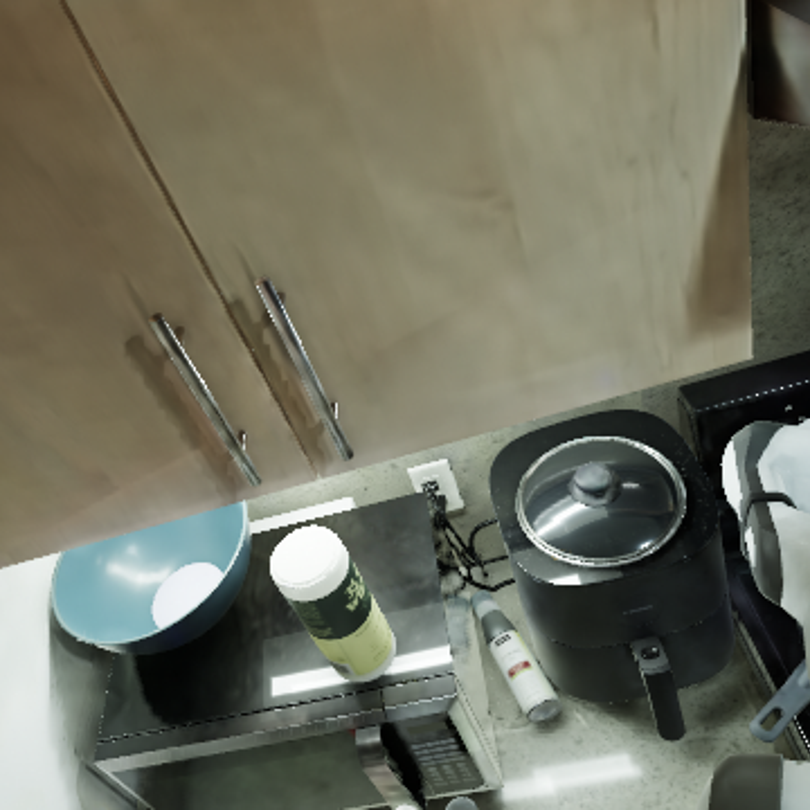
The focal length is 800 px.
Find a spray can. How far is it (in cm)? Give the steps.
Location: (493, 626)
Endpoints: (477, 593), (549, 719)
Size in the image = sqrt((549 - 477)^2 + (719 - 593)^2) = 145 px
Physical size: about 21.0 cm
Distance from the camera = focal length * physical size / size in the image = 800 * 21.0 / 145 = 115.9 cm
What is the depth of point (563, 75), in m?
0.539
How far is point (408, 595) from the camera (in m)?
1.027
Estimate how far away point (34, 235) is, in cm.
61.3
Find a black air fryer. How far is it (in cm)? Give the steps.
Location: (617, 604)
Endpoints: (579, 416), (643, 638)
Size in the image = sqrt((643 - 579)^2 + (638 - 416)^2) = 231 px
Physical size: about 29.5 cm
Distance from the camera = focal length * physical size / size in the image = 800 * 29.5 / 231 = 102.2 cm
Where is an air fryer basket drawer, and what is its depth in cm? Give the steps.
Location: (662, 673)
Endpoints: (552, 681), (728, 660)
Size in the image = sqrt((728 - 552)^2 + (681 - 660)^2) = 177 px
Physical size: about 22.7 cm
Distance from the camera = focal length * physical size / size in the image = 800 * 22.7 / 177 = 102.6 cm
